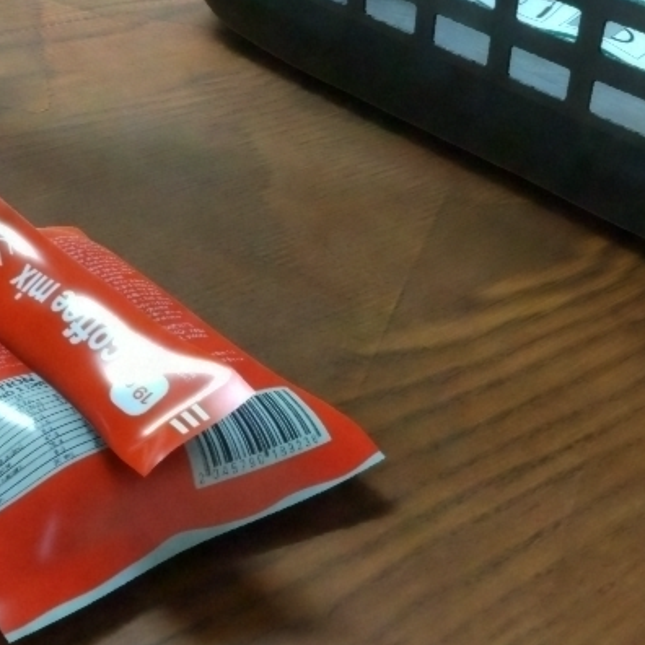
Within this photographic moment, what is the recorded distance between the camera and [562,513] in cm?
37.1

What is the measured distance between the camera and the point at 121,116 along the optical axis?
21.33 inches

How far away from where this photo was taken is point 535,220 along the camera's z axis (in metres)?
0.518

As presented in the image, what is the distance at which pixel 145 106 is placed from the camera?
0.554 metres

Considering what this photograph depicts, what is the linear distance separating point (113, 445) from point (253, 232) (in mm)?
176

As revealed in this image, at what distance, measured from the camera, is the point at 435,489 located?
1.216ft

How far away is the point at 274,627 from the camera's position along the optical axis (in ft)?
1.043

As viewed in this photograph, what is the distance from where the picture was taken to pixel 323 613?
32.4 cm

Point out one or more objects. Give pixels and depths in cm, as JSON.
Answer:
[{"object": "red stick package", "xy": [35, 308], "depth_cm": 34.0}, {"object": "gray plastic basket", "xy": [557, 105], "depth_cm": 49.7}]

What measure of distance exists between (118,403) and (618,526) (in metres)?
0.140

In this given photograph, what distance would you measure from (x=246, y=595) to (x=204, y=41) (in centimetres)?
36.2

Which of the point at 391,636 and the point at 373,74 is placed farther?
the point at 373,74

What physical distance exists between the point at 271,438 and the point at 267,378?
2.2 cm

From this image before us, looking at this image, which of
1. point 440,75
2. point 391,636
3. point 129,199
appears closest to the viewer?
point 391,636

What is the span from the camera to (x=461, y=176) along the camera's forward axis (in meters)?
0.541

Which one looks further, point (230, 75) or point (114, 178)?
point (230, 75)

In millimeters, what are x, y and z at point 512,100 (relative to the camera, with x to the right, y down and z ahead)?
(71, -83, 511)

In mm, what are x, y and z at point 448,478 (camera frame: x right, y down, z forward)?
(34, 42, 376)
